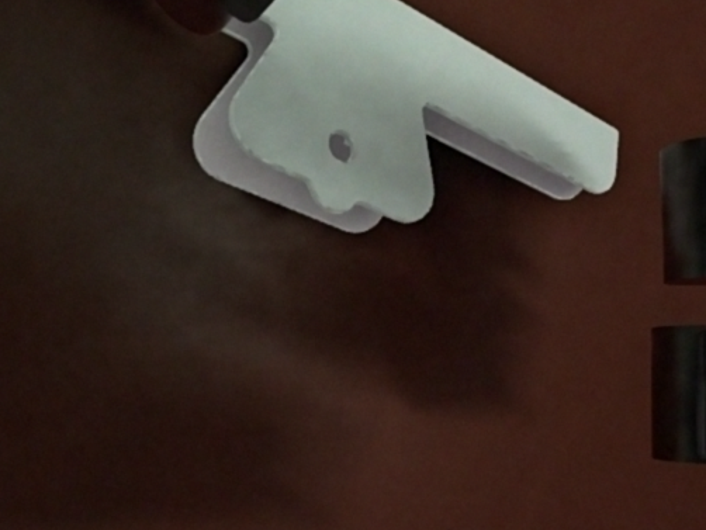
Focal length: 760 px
Q: What's the 3D distance the white bag clip at (332, 73) to pixel (528, 196) in inches? Use a full sentence.
A: A straight line from the white bag clip at (332, 73) to pixel (528, 196) would be 2.6 in long.
Q: Pixel (425, 16) — depth in inches? Use a full sentence.
A: Along the camera's viewing axis, pixel (425, 16) is 6.4 in out.
Q: Compute the norm of the vector from pixel (442, 277) to pixel (90, 200). Report lengths in inches. Use a full sentence.
A: The Euclidean distance from pixel (442, 277) to pixel (90, 200) measures 3.2 in.
Q: Give the depth of pixel (456, 6) relative to the camera. Report lengths in inches. Use a full sentence.
A: The camera is separated from pixel (456, 6) by 6.9 in.
Q: From the camera's point of view, is the white bag clip at (332, 73) more than 9 in away?
A: no
Q: Please give distance of pixel (456, 6) from pixel (425, 16). Report lengths in inches. Use a full sentence.
A: The distance from pixel (456, 6) to pixel (425, 16) is 0.6 in.
Q: Range to pixel (528, 196) in inches? Use a full sentence.
A: Looking through the camera, pixel (528, 196) is about 7.5 in away.
